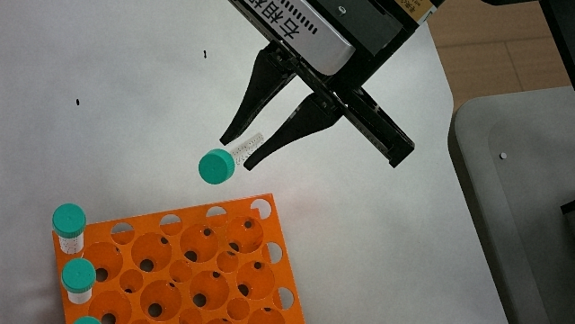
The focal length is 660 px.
Taking depth into account, the orange test tube rack at <136, 305> and the spot at <418, 173> are 304 millimetres apart.
Taking depth into account, the spot at <72, 263> and the spot at <51, 285> are 121 millimetres apart.
Taking depth into account, the spot at <276, 184> and the spot at <490, 97> are 475 millimetres apart.
Taking depth into account, the spot at <554, 14> and the spot at <323, 196> are 337 millimetres apart.
Along the camera's viewing axis, the orange test tube rack at <136, 305> is 473 millimetres out.
Seen from the camera, of the spot at <51, 285> and the spot at <276, 184> the further one is the spot at <276, 184>.
Seen from the camera, the spot at <490, 97> lies at a depth of 947 millimetres.
In camera coordinates, the spot at <323, 196> has a depth of 606 millimetres.
